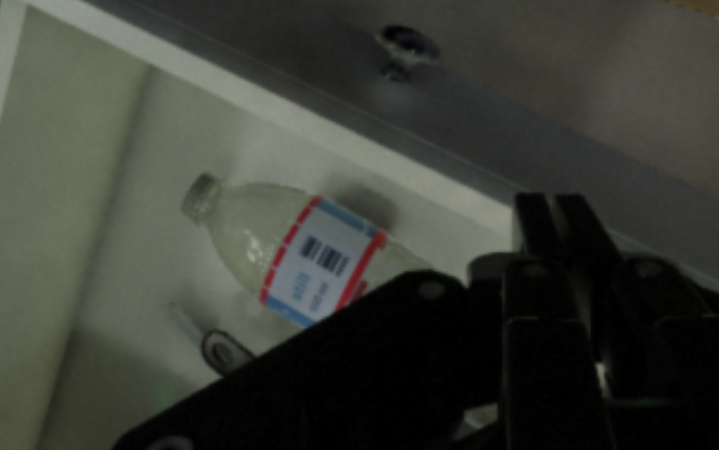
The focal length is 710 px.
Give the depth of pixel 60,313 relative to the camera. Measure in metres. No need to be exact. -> approximately 0.46 m
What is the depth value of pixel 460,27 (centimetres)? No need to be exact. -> approximately 106 cm
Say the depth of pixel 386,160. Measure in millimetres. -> approximately 246 mm
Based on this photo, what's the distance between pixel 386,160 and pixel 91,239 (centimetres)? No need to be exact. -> approximately 26 cm
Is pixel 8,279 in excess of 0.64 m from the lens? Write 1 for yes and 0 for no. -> 0
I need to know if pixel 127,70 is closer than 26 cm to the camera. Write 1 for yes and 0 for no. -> 0
